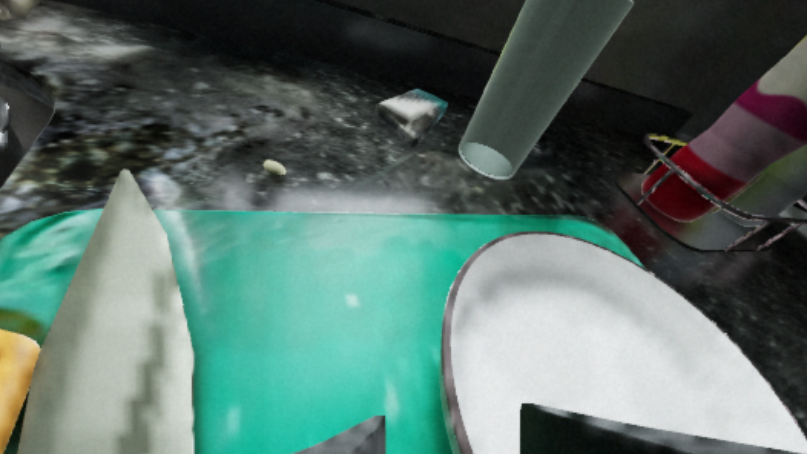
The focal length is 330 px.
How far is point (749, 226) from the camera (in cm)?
42.2
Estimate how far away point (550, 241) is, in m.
0.209
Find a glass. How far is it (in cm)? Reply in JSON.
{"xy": [576, 9], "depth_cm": 21.1}
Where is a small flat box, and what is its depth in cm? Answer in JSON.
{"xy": [396, 111], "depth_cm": 30.3}
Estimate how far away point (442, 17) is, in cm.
37.4
